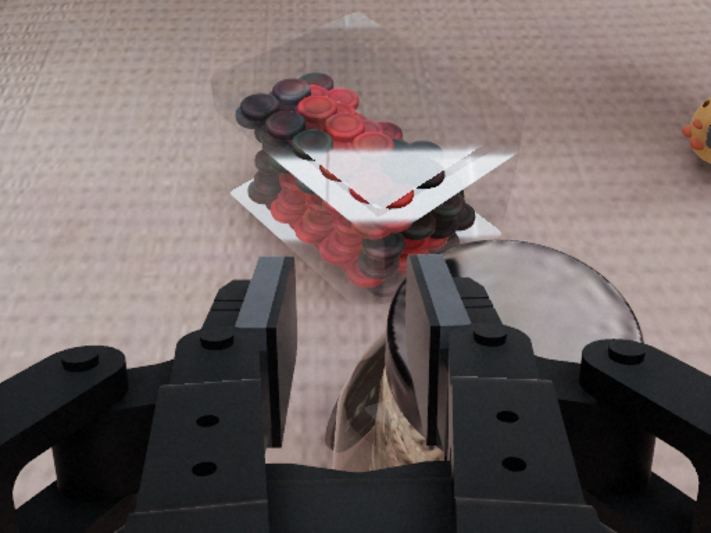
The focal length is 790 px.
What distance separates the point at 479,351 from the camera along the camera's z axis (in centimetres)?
11.3

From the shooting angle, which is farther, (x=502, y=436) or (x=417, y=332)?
(x=417, y=332)

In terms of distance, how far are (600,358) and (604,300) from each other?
0.359ft

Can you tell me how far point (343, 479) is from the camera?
8.7 cm

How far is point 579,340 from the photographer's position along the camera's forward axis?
0.20 m

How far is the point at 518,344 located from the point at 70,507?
0.223 feet

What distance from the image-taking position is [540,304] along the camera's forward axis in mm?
213

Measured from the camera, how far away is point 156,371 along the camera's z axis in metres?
0.12

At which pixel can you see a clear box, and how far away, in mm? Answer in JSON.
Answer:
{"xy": [452, 225], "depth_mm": 319}

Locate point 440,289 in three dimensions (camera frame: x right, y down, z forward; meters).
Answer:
(0.015, 0.004, 0.138)

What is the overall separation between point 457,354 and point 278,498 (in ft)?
0.13

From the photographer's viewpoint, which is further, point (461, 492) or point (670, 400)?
point (670, 400)

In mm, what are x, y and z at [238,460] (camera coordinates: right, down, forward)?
(-12, 20, 79)

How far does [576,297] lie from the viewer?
0.705 ft

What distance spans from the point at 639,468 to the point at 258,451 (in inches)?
2.35

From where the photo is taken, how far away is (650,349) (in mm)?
113

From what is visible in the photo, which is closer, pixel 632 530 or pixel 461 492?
pixel 461 492

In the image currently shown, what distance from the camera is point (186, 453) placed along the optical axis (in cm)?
8.0
